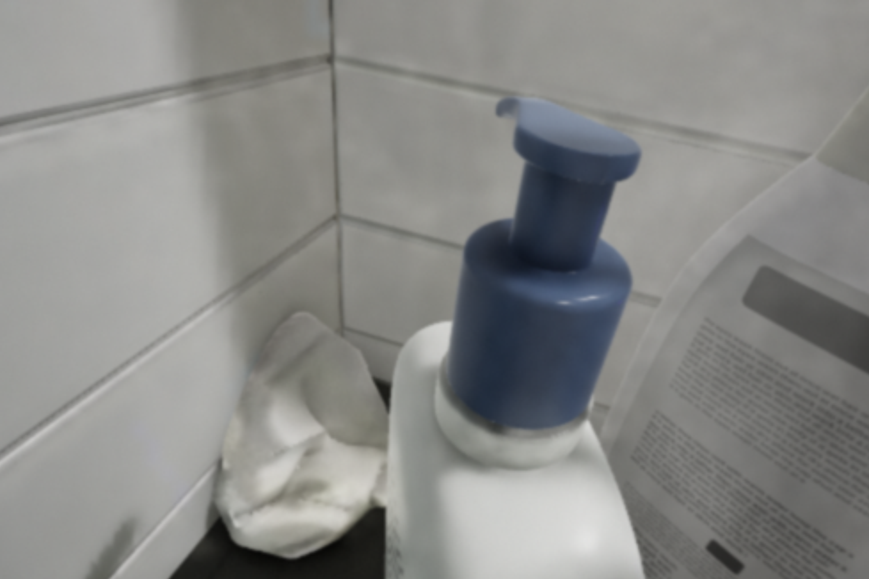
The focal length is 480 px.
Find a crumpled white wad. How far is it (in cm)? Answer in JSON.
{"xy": [317, 425], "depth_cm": 22.4}
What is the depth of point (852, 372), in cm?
12.4
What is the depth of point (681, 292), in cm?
15.8
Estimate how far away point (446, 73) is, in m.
0.19
